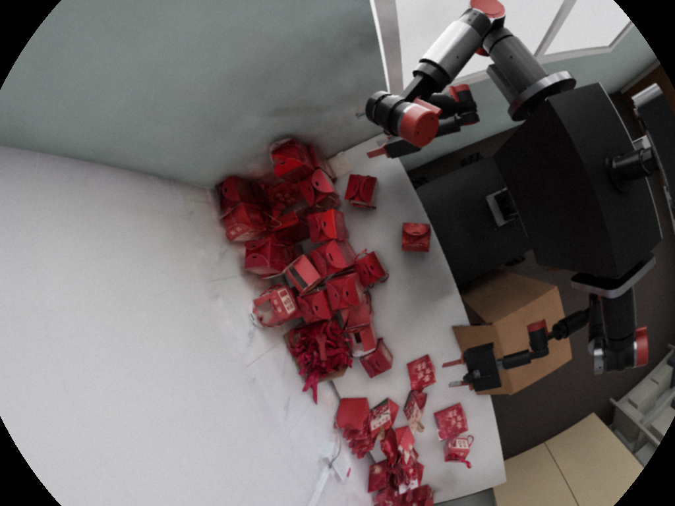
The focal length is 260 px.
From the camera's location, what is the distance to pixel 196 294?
0.567 metres

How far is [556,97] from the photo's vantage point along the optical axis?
0.234 metres

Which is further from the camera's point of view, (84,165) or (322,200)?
(322,200)

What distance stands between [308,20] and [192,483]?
880 millimetres

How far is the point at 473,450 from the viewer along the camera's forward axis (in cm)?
82.6

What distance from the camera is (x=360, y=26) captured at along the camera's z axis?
0.368m

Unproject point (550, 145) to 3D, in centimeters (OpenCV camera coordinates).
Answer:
(34.4, -17.4, 29.0)

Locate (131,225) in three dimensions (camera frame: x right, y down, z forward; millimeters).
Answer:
(-453, -60, 440)

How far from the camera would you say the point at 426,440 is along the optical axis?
2.902ft

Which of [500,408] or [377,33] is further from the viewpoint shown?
[500,408]

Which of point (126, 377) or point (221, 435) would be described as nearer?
point (126, 377)

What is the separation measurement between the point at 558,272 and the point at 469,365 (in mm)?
1351

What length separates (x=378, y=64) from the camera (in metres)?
0.506

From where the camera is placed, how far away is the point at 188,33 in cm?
24.8

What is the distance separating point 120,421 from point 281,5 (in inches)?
28.64

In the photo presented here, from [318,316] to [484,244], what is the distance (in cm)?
94.9

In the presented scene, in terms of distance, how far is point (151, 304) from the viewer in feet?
1.412
